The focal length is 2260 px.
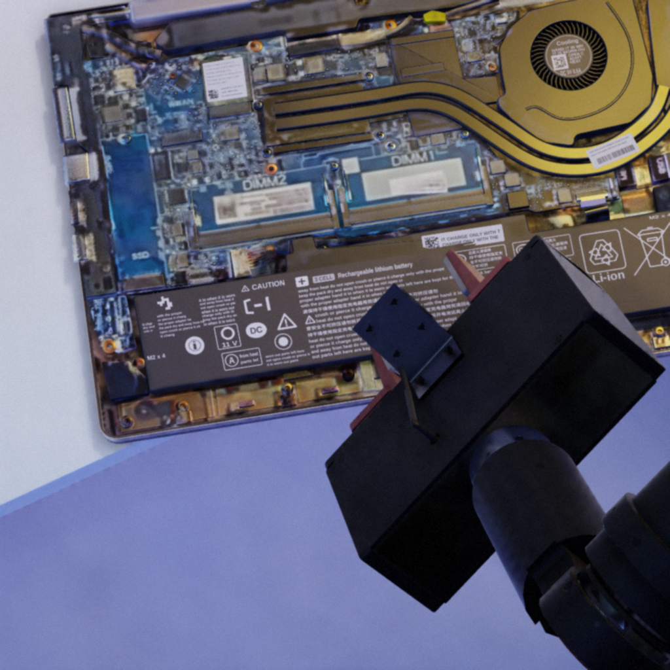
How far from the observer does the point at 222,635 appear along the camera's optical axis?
214.7cm

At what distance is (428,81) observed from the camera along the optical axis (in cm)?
117.5

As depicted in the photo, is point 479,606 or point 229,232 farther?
point 479,606

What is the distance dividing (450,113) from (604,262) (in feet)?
0.371

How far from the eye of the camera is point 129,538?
2.183m

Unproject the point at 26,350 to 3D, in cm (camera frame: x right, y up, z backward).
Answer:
(-15.7, -0.8, -114.8)

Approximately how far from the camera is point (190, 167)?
3.826 ft

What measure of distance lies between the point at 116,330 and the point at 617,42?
0.990 feet

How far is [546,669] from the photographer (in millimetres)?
2126

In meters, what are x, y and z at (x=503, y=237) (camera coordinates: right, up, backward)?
(0.085, 0.050, -1.144)

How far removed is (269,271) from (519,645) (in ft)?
3.472

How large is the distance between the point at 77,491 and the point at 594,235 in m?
1.143

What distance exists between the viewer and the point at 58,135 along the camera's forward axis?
3.848 ft

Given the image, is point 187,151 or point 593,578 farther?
point 187,151

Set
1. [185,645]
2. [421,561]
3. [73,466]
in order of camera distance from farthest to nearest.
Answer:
[185,645], [73,466], [421,561]

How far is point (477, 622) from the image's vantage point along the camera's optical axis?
7.034 ft

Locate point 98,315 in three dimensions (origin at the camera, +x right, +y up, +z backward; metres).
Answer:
(-0.119, 0.010, -1.140)

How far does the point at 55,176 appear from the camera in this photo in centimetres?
118.1

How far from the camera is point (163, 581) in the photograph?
216.7 cm

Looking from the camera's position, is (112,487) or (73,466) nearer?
(73,466)

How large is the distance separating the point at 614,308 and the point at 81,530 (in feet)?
4.277

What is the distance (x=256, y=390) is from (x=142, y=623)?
1.066 m

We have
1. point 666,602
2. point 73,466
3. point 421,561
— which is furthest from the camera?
point 73,466
